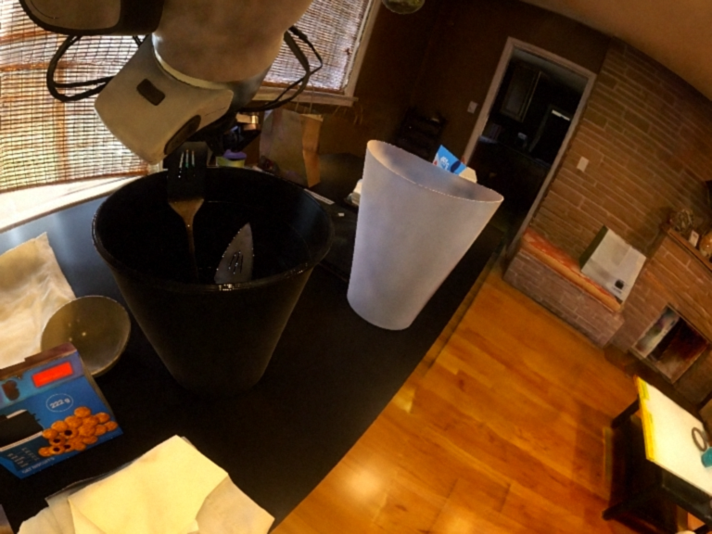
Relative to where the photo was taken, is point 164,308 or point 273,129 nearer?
point 164,308

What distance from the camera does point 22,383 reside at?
0.565ft

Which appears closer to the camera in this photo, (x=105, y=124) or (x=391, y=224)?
(x=105, y=124)

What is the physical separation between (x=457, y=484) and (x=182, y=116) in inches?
57.23

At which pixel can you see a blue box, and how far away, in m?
(43,399), 0.191 m

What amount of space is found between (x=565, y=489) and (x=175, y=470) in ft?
5.748

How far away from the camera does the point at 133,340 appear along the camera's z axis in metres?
0.430

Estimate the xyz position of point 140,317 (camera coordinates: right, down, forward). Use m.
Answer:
(-0.221, 0.052, 0.266)

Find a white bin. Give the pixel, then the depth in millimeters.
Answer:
(391, 282), 556 millimeters

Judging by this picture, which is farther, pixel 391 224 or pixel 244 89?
pixel 391 224

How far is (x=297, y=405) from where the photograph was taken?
44.4cm

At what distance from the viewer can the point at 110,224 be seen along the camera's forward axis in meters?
0.279

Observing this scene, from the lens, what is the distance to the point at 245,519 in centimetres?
26.4

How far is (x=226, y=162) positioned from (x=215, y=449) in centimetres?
78.2

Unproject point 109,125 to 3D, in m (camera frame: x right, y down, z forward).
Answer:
(-0.149, -0.086, 0.135)

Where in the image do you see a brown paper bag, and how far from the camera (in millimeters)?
[294, 163], 1067 millimeters

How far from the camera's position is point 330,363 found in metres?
0.528

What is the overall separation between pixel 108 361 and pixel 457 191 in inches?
27.57

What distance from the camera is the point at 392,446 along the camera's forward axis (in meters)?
1.159

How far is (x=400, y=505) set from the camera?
3.095 ft
